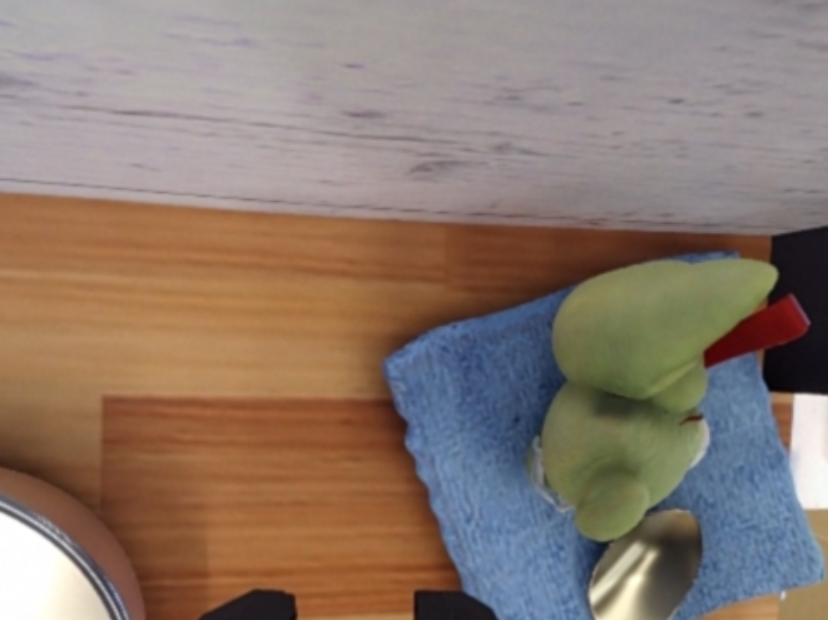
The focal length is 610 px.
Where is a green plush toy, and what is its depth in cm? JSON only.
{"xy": [631, 341], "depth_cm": 11.9}
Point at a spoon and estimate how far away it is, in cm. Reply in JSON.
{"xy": [628, 617], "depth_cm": 17.0}
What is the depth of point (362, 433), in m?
0.163
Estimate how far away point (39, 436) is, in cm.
14.9
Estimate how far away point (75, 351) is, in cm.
14.9
